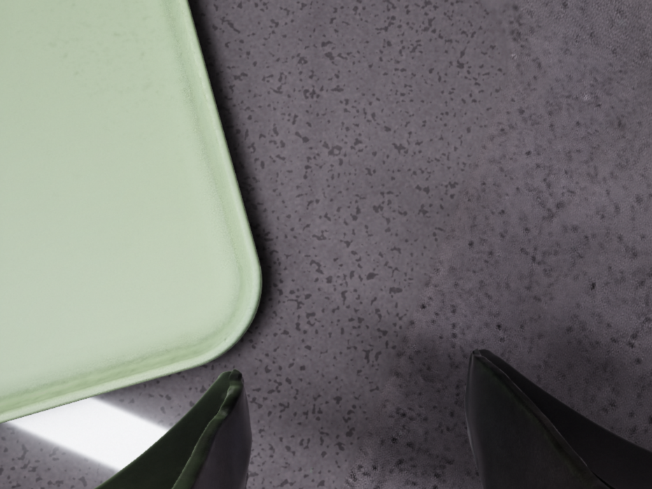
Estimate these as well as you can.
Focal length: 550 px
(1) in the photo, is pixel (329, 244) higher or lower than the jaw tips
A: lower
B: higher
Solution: B
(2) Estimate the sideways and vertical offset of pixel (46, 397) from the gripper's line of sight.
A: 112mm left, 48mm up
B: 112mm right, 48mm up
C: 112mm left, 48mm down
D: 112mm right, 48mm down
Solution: C
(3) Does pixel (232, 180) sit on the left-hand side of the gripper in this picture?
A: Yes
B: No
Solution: A
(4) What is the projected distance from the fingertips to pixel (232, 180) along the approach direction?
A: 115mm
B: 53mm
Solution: A
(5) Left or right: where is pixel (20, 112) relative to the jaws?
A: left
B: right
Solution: A
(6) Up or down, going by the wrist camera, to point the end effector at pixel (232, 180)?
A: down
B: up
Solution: B
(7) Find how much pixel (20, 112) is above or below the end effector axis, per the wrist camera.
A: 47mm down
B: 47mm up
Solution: B
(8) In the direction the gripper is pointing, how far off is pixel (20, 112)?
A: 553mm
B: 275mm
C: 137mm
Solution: C
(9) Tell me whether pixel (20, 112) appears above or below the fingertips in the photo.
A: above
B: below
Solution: A
